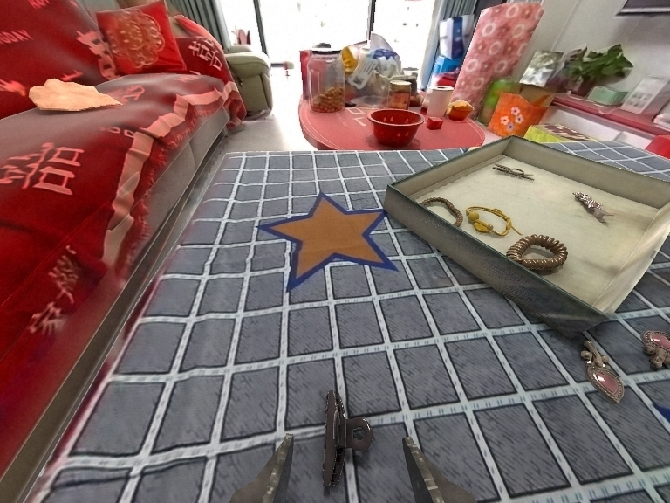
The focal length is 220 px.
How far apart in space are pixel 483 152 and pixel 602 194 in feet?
0.53

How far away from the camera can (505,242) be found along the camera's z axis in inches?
9.45

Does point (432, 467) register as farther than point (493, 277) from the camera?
No

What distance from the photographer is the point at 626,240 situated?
0.24 m

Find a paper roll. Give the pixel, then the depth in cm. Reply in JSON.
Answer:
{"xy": [437, 94], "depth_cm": 87.8}

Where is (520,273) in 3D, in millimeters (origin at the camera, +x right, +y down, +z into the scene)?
(148, 18, 179)

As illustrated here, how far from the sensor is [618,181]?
30.1cm

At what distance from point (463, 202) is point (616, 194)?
21.8 centimetres

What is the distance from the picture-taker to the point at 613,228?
257 millimetres

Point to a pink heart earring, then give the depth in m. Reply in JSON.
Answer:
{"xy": [600, 371], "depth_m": 0.154}

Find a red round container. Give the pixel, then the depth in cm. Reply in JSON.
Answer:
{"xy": [402, 127], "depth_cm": 63.8}

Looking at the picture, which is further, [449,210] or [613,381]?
[449,210]

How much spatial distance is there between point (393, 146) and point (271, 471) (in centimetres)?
78.3

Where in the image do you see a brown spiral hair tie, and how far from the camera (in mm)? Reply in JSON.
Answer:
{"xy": [557, 250], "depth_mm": 219}

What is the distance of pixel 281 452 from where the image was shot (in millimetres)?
88

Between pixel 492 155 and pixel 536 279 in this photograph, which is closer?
pixel 536 279

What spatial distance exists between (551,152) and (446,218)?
0.24 m

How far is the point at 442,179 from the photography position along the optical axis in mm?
331

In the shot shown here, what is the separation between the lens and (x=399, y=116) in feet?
2.52

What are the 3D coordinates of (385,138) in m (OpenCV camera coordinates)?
(0.156, -0.351, 0.697)

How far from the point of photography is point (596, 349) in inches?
6.31
